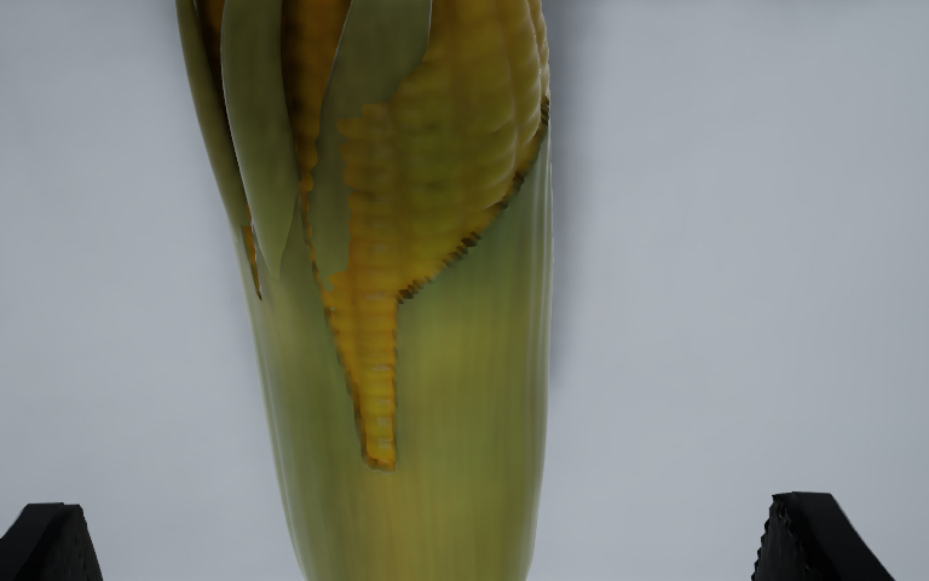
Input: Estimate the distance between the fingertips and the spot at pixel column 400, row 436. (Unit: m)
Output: 0.029 metres.
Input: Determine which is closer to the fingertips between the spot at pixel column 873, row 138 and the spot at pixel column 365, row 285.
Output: The spot at pixel column 365, row 285.
